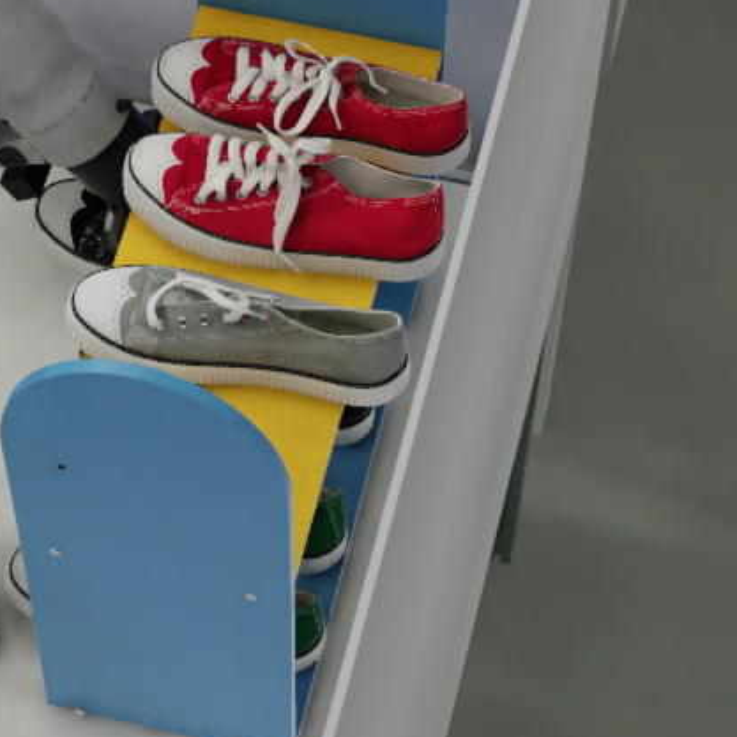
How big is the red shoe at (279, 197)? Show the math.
Real size ≈ 24.5 cm
Edge pixels: (123, 180), (445, 216)
Size in pixels = √((445 - 123)² + (216 - 180)²) = 324 px
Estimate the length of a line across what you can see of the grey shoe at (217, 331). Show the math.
Real size ≈ 25.6 cm
Edge pixels: (67, 300), (409, 371)
Size in pixels = √((409 - 67)² + (371 - 300)²) = 349 px
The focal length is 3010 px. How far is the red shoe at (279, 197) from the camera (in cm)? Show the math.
Depth = focal length · real size / size in pixels = 3010 · 24.5 / 324 = 227.6 cm
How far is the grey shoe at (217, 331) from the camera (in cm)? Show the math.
Depth = focal length · real size / size in pixels = 3010 · 25.6 / 349 = 220.8 cm
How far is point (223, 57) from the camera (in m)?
2.314
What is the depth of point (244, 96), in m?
2.288
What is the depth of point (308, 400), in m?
2.212
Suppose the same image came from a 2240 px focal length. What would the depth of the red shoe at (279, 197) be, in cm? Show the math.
Depth = focal length · real size / size in pixels = 2240 · 24.5 / 324 = 169.4 cm
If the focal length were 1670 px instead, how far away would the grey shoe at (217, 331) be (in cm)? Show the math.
Depth = focal length · real size / size in pixels = 1670 · 25.6 / 349 = 122.5 cm
